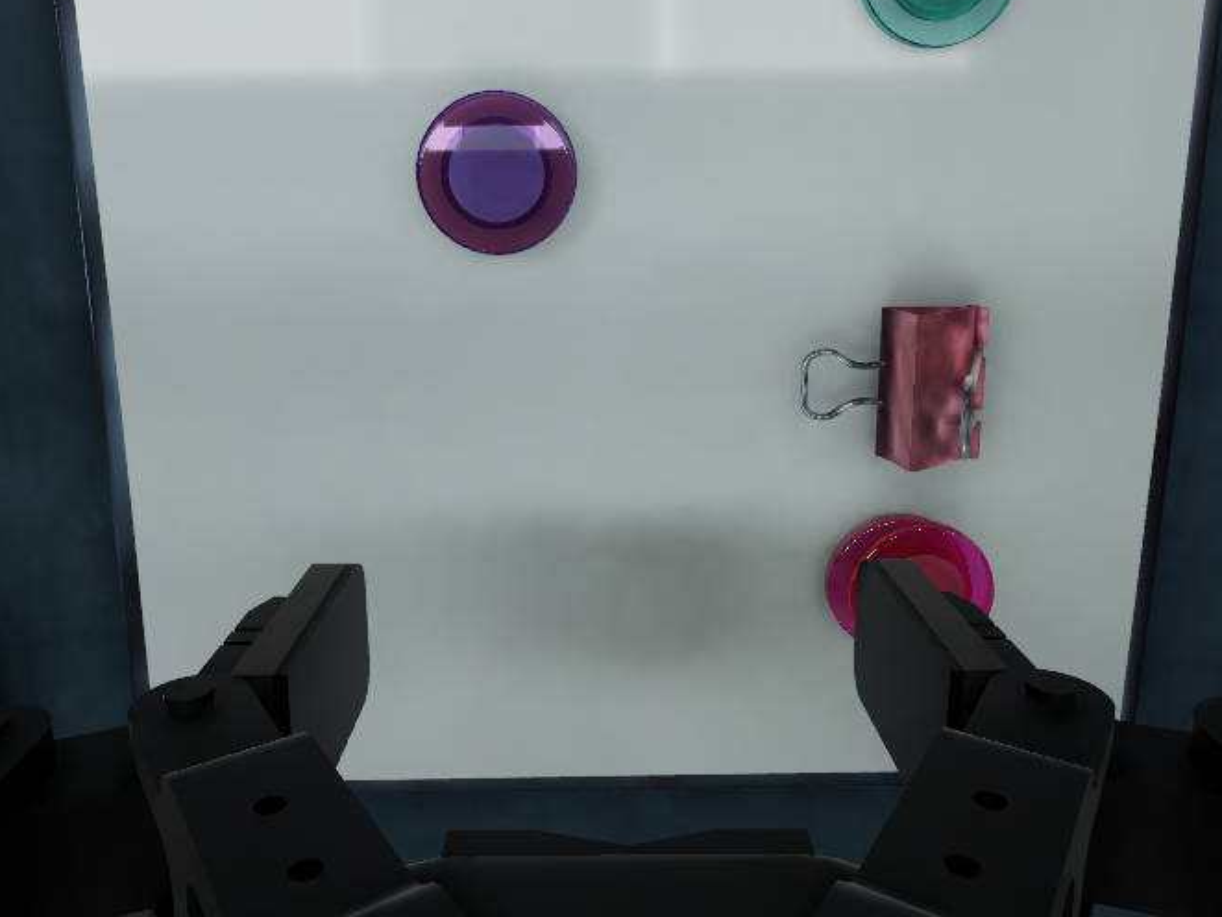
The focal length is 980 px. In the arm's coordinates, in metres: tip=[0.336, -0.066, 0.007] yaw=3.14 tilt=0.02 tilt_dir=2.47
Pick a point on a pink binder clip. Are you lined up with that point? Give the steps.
Pink binder clip: pixel (927, 385)
Spot straight below the gripper: (599, 487)
Offset right in the image ≈ 0.065 m
Offset up in the image ≈ 0.025 m
Image right, in the arm's axes = (cos(yaw), sin(yaw)) = (cos(3.14), sin(3.14)) = (-1.000, 0.002)
Image up, in the arm's axes = (-sin(yaw), cos(yaw)) = (-0.002, -1.000)
Move = offset right · image right + offset up · image up = 0.065 · (-1.000, 0.002) + 0.025 · (-0.002, -1.000) = (-0.065, -0.025) m
New position = tip + move = (0.336, -0.066) + (-0.065, -0.025) = (0.271, -0.091) m
Distance to move = √((-0.065)² + (-0.025)²) = 0.070 m
Lined up (within 0.02 m)? 0.070 ≥ 0.02, so no
